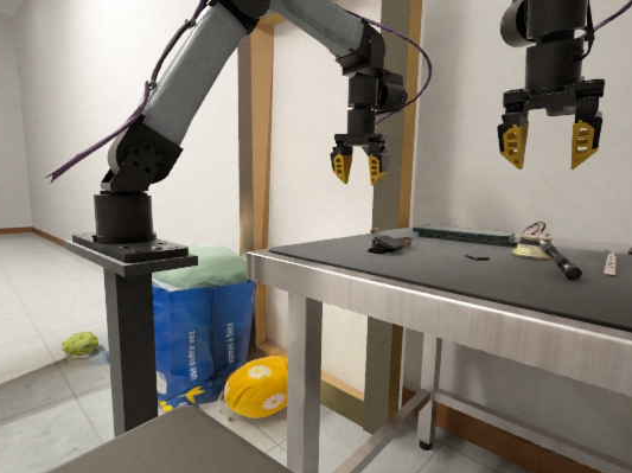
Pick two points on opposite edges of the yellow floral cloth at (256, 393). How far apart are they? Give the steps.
Real size ≈ 16.9 cm
Edges: (256, 359), (256, 418)
Apparent size = 418 − 359 = 59 px
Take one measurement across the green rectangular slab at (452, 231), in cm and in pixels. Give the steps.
Real size ≈ 17.6 cm
Edges: (412, 228), (513, 237)
Apparent size = √((513 − 412)² + (237 − 228)²) = 101 px
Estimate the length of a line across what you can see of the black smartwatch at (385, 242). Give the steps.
Real size ≈ 4.2 cm
Edges: (374, 237), (400, 250)
Apparent size = √((400 − 374)² + (250 − 237)²) = 29 px
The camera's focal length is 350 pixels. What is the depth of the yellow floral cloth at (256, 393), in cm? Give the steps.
Depth = focal length × real size ÷ apparent size = 350 × 16.9 ÷ 59 = 100.3 cm
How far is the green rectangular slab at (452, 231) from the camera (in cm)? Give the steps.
Depth = focal length × real size ÷ apparent size = 350 × 17.6 ÷ 101 = 61.0 cm
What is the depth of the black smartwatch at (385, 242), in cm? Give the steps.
Depth = focal length × real size ÷ apparent size = 350 × 4.2 ÷ 29 = 50.7 cm
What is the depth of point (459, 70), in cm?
92.5
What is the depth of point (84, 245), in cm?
45.2
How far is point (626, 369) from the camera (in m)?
0.241
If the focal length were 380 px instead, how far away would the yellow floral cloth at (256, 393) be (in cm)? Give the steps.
Depth = focal length × real size ÷ apparent size = 380 × 16.9 ÷ 59 = 108.8 cm
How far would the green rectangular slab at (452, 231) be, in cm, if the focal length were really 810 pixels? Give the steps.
Depth = focal length × real size ÷ apparent size = 810 × 17.6 ÷ 101 = 141.1 cm
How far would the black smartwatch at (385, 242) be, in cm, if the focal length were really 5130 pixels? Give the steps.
Depth = focal length × real size ÷ apparent size = 5130 × 4.2 ÷ 29 = 743.0 cm
